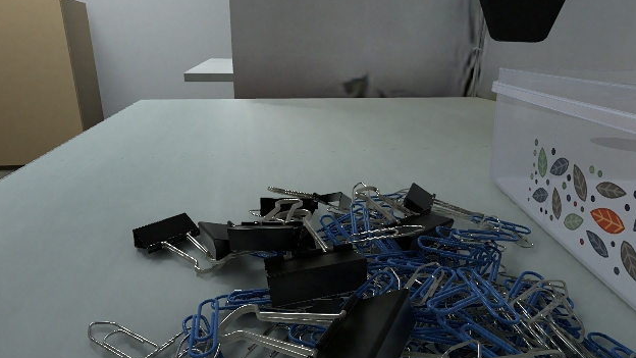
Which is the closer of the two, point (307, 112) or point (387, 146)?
point (387, 146)

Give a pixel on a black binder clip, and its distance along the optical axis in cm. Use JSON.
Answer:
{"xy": [379, 331], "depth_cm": 9.1}

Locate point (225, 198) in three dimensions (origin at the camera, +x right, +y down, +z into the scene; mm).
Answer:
(-55, 12, 235)

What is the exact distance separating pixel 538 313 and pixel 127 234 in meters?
0.173

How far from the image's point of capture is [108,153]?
1.067 feet

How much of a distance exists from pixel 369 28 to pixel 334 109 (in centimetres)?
20.1

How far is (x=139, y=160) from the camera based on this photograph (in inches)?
12.08

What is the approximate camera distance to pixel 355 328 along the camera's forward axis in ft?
0.324

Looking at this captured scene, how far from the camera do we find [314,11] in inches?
25.64

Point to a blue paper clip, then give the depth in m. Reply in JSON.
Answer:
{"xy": [215, 333], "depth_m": 0.111}

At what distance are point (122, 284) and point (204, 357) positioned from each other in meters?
0.065

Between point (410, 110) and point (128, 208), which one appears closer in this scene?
point (128, 208)

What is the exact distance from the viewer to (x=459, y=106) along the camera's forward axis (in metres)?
0.624

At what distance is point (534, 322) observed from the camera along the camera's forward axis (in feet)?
0.375

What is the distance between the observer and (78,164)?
29.4cm

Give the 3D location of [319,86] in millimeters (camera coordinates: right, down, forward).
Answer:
(3, -162, 687)

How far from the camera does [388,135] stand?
41.1 centimetres

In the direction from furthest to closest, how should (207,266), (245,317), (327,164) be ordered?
(327,164) → (207,266) → (245,317)

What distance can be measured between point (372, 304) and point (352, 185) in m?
0.157
